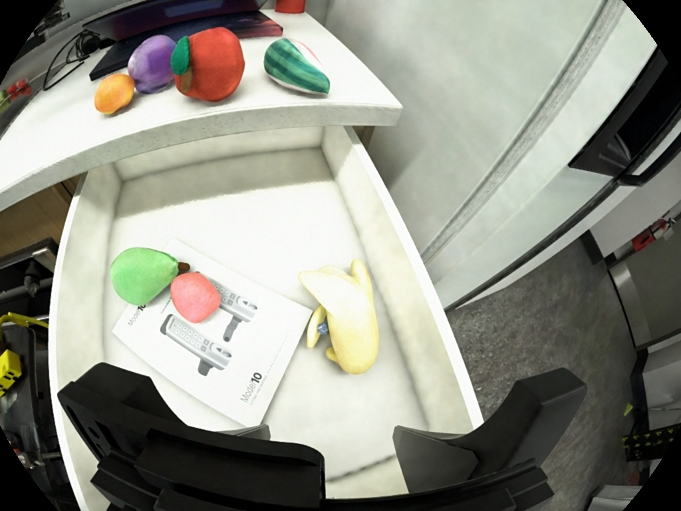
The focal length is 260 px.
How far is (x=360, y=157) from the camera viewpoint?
1.003 feet

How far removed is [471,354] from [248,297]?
1.132 metres

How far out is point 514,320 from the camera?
46.85 inches

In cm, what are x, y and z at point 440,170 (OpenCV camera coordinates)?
(14.1, -11.9, 33.7)

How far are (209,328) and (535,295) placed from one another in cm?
171.6

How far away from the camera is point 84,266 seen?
21.0 centimetres

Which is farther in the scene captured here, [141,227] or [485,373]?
[485,373]

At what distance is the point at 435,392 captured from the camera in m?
0.234

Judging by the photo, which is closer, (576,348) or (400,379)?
(400,379)

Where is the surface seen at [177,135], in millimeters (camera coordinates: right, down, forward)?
(-162, -120, 207)

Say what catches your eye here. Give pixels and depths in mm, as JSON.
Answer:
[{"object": "red toy", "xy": [189, 303], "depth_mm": 226}, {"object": "purple toy", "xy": [157, 63], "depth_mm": 179}, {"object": "small orange toy fruit", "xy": [106, 100], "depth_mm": 163}, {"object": "pale yellow toy", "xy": [327, 287], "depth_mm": 258}, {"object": "freezer door", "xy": [564, 177], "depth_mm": 195}, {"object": "green striped toy", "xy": [288, 66], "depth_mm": 210}]

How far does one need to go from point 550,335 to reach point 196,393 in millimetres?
1765

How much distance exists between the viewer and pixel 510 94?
196 millimetres

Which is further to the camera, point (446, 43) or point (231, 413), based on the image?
point (446, 43)

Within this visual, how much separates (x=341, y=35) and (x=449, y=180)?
50.5 centimetres

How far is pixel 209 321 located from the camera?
0.266m

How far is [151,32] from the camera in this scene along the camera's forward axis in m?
0.299

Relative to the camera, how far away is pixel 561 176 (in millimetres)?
190
